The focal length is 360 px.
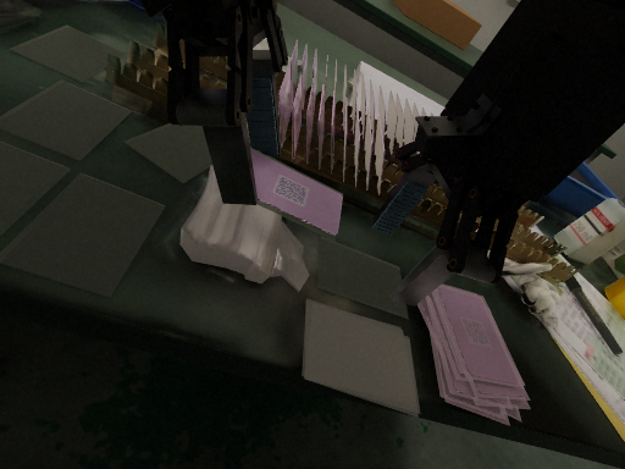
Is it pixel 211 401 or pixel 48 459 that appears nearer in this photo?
pixel 48 459

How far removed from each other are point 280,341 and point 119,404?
78.6cm

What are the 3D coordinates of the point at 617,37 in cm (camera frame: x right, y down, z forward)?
(13.9, -9.0, 16.6)

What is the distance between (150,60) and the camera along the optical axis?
0.36 m

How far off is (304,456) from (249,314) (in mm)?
860

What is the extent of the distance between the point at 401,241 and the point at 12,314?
339 mm

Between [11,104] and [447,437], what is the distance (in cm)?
135.1

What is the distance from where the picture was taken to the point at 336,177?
0.39 meters

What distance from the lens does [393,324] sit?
31.5 cm

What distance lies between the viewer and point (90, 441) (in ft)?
2.52

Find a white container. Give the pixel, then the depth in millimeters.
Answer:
[579, 236], 592 millimeters

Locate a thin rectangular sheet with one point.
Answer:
(73,58)

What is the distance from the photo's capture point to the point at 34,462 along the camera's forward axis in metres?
0.71

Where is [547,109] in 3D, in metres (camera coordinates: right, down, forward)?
(0.123, -0.065, 0.190)

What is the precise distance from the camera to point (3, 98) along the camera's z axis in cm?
28.7

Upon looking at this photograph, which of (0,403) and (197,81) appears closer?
(197,81)

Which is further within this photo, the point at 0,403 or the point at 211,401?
the point at 211,401

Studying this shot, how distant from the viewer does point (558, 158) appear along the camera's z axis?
20.3 cm

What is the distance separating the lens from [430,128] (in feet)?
0.76
